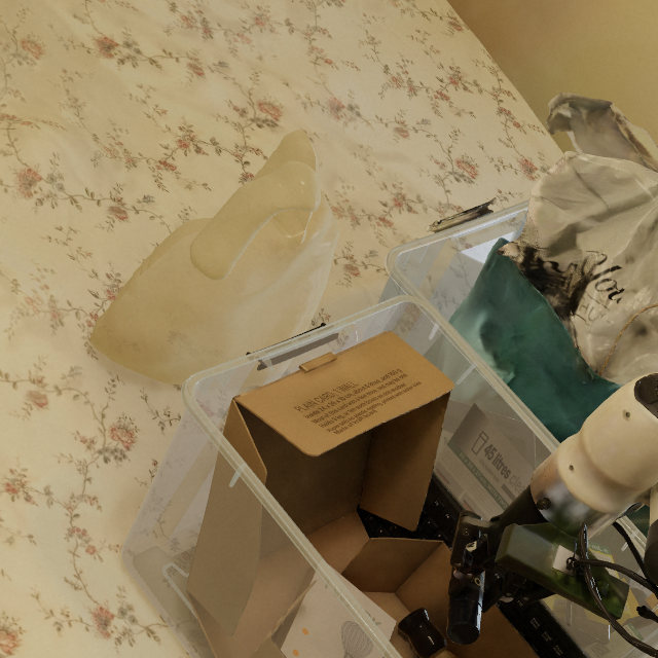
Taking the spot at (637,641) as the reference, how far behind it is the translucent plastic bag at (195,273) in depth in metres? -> approximately 0.27 m
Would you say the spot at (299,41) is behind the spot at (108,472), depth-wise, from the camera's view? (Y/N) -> Y
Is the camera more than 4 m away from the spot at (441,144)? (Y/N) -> N
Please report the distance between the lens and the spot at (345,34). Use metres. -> approximately 2.72 m
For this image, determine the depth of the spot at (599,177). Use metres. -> approximately 2.12 m
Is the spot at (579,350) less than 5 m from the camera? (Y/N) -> Y
